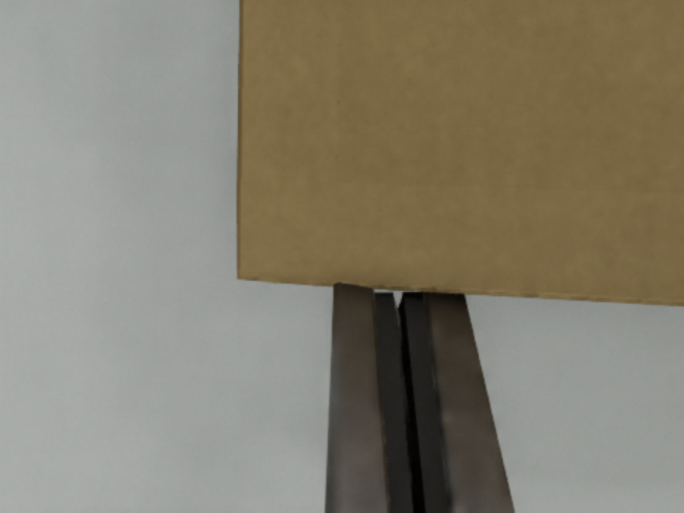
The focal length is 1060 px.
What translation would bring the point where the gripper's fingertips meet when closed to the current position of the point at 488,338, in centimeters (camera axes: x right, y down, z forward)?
(1.9, 0.2, 6.2)

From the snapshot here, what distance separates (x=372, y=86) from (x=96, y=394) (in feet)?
0.31

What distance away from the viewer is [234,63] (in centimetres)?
17.2

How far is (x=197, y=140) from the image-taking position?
0.568 ft

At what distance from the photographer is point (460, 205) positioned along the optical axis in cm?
10.5

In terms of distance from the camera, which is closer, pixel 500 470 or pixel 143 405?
pixel 500 470

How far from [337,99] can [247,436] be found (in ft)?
0.29

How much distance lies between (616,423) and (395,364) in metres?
0.09

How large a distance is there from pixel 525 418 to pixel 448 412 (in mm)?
87

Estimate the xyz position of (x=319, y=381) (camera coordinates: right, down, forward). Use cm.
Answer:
(-0.4, 2.1, 17.8)

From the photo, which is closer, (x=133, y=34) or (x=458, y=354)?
(x=458, y=354)

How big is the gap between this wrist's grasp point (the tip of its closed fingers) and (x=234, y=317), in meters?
0.06

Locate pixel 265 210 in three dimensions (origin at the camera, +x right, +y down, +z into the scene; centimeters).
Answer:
(-0.8, -0.5, 10.9)

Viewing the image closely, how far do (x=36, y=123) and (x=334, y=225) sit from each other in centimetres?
8.3

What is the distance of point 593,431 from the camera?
0.594ft

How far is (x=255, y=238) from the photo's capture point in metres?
0.11

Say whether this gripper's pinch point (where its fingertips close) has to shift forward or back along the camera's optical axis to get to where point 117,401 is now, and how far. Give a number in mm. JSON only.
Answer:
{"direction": "forward", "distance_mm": 61}

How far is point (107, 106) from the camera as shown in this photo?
17.2 cm

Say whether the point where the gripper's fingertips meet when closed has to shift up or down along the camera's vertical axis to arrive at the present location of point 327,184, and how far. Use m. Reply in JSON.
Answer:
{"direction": "up", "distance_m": 0.018}

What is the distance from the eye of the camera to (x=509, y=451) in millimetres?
181

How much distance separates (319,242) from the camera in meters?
0.11

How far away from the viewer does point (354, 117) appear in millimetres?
106

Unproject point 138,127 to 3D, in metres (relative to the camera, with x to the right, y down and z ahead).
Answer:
(-0.033, -0.021, 0.172)

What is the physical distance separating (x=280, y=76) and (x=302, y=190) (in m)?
0.01
